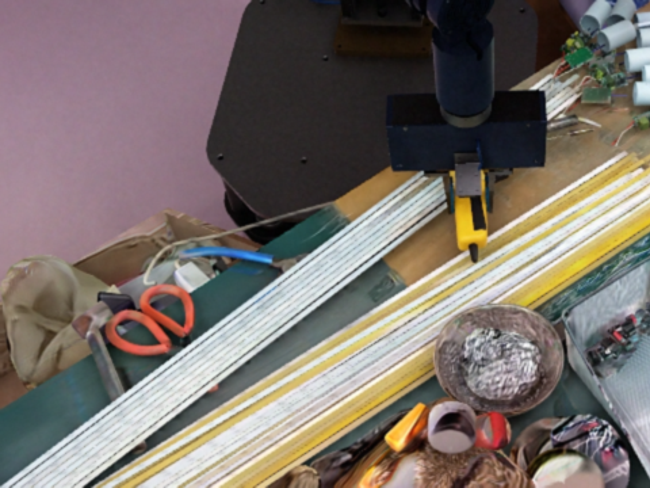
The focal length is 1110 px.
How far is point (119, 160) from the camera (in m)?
2.358
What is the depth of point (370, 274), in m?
1.245
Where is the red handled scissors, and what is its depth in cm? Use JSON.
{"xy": [118, 317], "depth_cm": 121.3}
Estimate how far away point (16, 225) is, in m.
2.275
